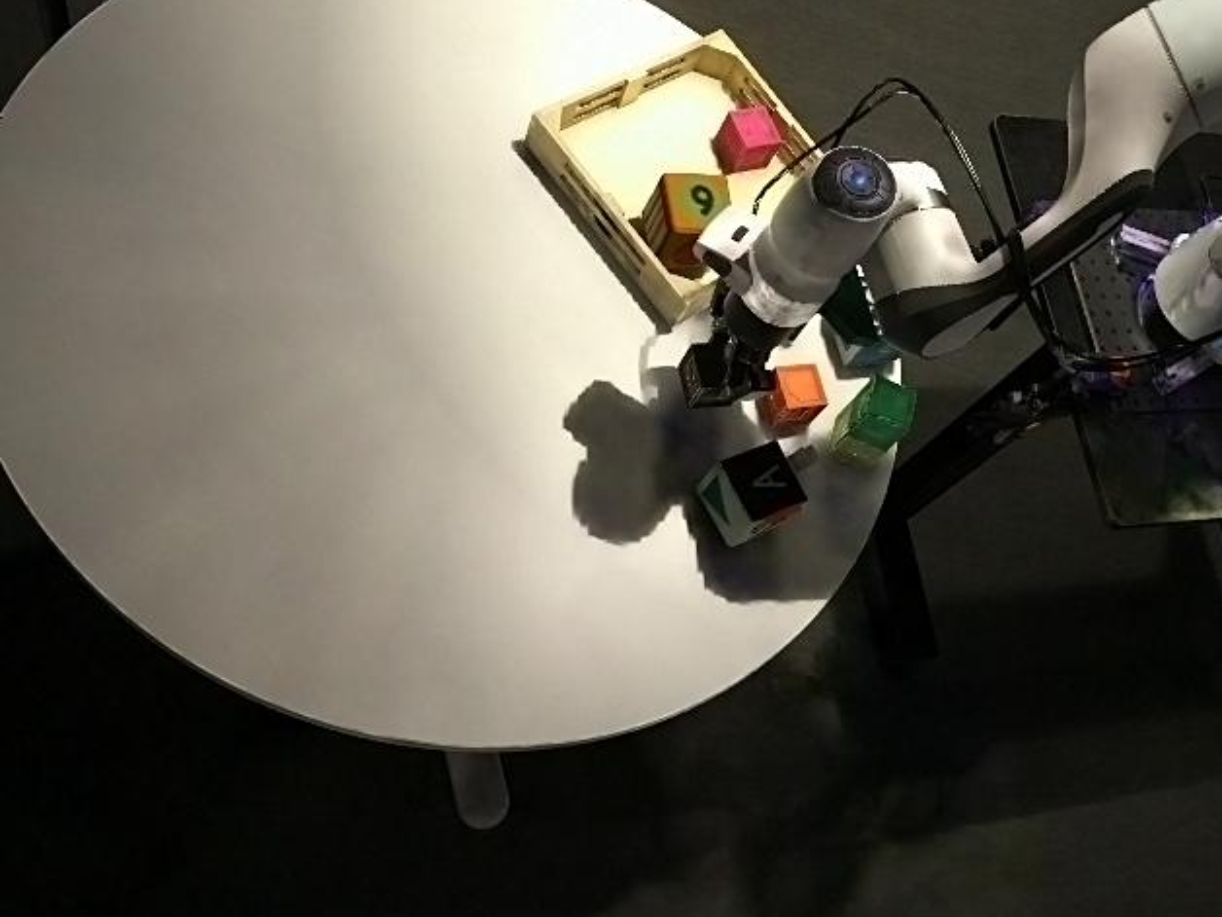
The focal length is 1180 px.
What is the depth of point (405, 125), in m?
1.332
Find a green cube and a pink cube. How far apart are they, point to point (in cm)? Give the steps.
Green cube: pixel (888, 415), depth ~ 130.6 cm
Pink cube: pixel (746, 137), depth ~ 143.4 cm
Difference in the image plane ~ 38.6 cm
Depth difference = 143.4 - 130.6 = 12.8 cm
Total distance = sqrt(difference in the image plane**2 + depth difference**2) = sqrt(38.6**2 + 12.8**2) = 40.7 cm
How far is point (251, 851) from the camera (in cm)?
169.6
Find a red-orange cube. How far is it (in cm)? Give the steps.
Location: (808, 396)
Edge pixels: (790, 364), (797, 424)
Size in pixels = sqrt((797 - 790)**2 + (424 - 364)**2) = 60 px
Actual size ~ 7.0 cm
Depth = focal length * actual size / size in pixels = 1180 * 7.0 / 60 = 137.7 cm
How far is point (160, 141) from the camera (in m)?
1.221
